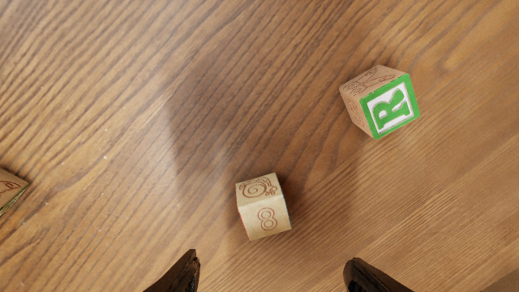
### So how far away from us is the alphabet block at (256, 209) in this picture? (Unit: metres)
approx. 0.172 metres

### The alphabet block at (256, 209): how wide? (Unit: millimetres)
approx. 30 millimetres

